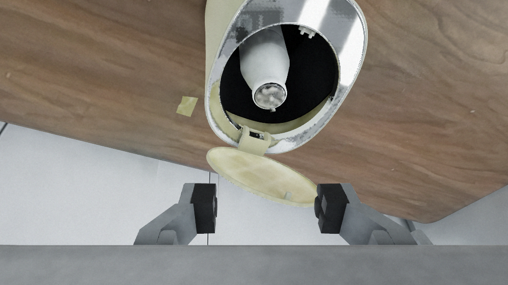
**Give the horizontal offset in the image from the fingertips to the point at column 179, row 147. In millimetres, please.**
Looks like 124mm left.

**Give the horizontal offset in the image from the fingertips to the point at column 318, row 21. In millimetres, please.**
Looks like 45mm right.

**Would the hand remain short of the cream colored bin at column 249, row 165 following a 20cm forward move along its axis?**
Nope.

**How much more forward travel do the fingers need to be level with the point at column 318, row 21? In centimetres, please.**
Still 13.1cm.

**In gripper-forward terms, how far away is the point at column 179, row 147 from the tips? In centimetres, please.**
34.1cm more.

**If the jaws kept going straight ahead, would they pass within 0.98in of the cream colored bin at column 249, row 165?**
Nope.

